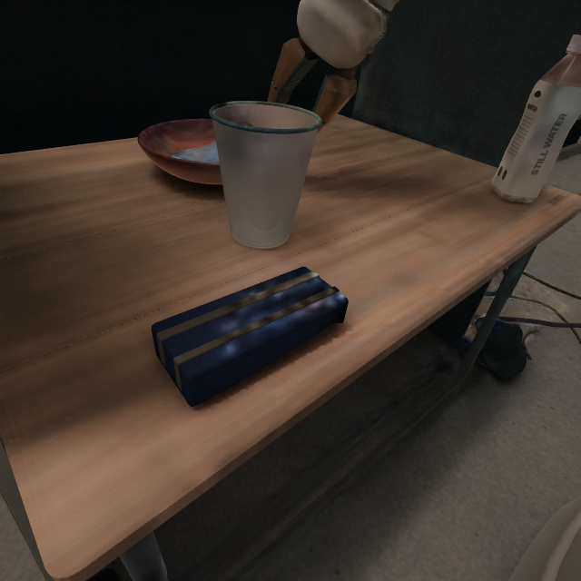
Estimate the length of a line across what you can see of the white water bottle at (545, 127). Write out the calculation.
Real size ≈ 6.5 cm
Endpoints: (522, 116), (565, 137)
Size in pixels = sqrt((565 - 522)^2 + (137 - 116)^2) = 48 px
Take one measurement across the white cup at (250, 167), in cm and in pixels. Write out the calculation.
Real size ≈ 14.3 cm
Endpoints: (232, 235), (269, 101)
Size in pixels = sqrt((269 - 232)^2 + (235 - 101)^2) = 139 px
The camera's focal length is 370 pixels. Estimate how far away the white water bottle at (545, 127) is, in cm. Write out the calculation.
Depth = focal length * real size / size in pixels = 370 * 6.5 / 48 = 50.1 cm
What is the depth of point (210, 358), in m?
0.230
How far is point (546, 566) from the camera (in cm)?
44.5
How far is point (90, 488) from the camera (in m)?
0.195
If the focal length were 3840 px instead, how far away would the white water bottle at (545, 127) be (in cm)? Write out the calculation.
Depth = focal length * real size / size in pixels = 3840 * 6.5 / 48 = 520.0 cm
